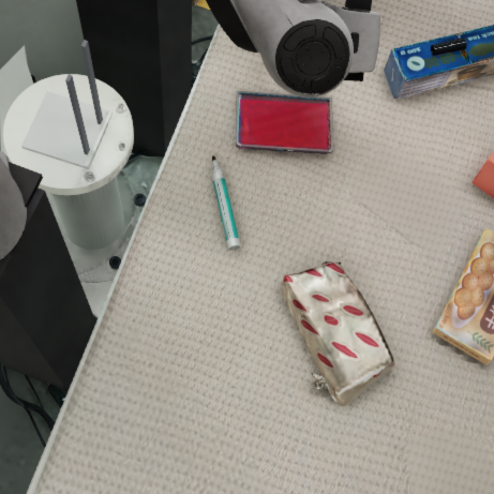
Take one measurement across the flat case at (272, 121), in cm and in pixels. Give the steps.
True size ~ 12.7 cm
Opposite edges: (235, 119), (333, 125)
Size in the image = sqrt((333 - 235)**2 + (125 - 119)**2) = 98 px
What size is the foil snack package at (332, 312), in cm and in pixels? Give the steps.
True size ~ 15.5 cm
Opposite edges: (316, 267), (362, 393)
Size in the image = sqrt((362 - 316)**2 + (393 - 267)**2) = 134 px
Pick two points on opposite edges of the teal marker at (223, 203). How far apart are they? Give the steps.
True size ~ 12.7 cm
Opposite edges: (212, 155), (234, 249)
Size in the image = sqrt((234 - 212)**2 + (249 - 155)**2) = 97 px
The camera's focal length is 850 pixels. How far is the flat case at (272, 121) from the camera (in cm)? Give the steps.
Distance from the camera = focal length * true size / size in the image = 850 * 12.7 / 98 = 110.2 cm
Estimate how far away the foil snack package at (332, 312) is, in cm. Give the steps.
Distance from the camera = focal length * true size / size in the image = 850 * 15.5 / 134 = 98.3 cm
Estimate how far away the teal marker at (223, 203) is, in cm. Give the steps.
Distance from the camera = focal length * true size / size in the image = 850 * 12.7 / 97 = 111.3 cm
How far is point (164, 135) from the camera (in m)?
1.646
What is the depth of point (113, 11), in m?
1.316
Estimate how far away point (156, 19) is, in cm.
129.3
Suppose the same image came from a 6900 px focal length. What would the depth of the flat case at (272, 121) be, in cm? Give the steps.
Distance from the camera = focal length * true size / size in the image = 6900 * 12.7 / 98 = 894.2 cm
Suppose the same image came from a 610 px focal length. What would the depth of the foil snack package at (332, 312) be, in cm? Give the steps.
Distance from the camera = focal length * true size / size in the image = 610 * 15.5 / 134 = 70.6 cm
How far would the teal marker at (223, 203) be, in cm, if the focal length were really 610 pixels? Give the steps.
Distance from the camera = focal length * true size / size in the image = 610 * 12.7 / 97 = 79.9 cm
